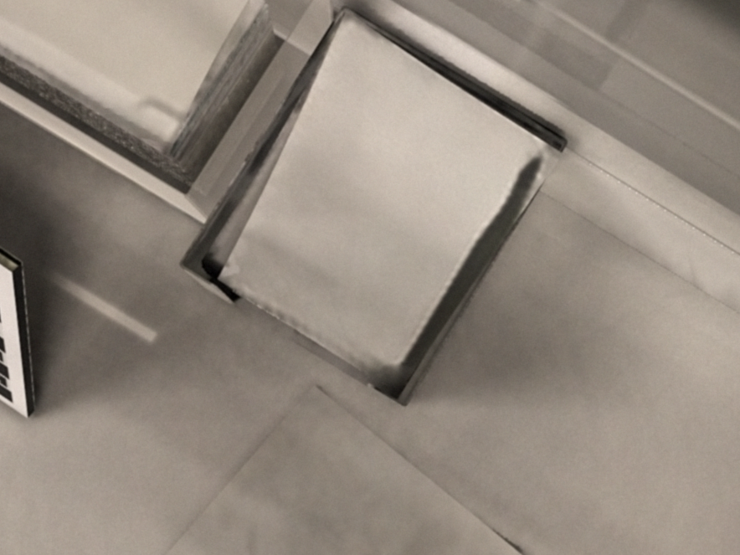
Exceeds 2 in in width: the napkins seen at (344, 254)?
a: Yes
b: No
Answer: a
